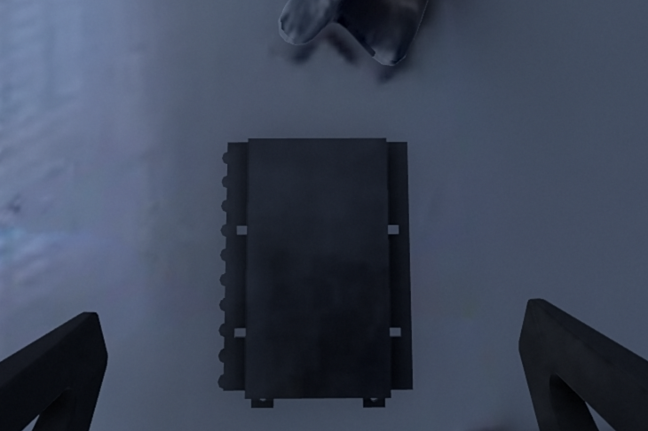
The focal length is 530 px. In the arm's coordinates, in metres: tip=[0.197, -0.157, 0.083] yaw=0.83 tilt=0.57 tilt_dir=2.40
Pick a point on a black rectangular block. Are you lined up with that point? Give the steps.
Black rectangular block: pixel (295, 302)
Spot straight below the gripper: (316, 287)
Error right in the image ≈ -0.008 m
Error up in the image ≈ -0.006 m
Image right, in the arm's axes = (cos(yaw), sin(yaw)) = (cos(0.83), sin(0.83)) = (0.675, 0.738)
Image up, in the arm's axes = (-sin(yaw), cos(yaw)) = (-0.738, 0.675)
Move = error right × image right + error up × image up = -0.008 × (0.675, 0.738) + (-0.006) × (-0.738, 0.675) = (-0.001, -0.010) m
New position = tip + move = (0.197, -0.157) + (-0.001, -0.010) = (0.196, -0.167) m
Distance to move = √((-0.001)² + (-0.010)²) = 0.010 m
Lined up (within 0.02 m)? 0.010 < 0.02, so yes
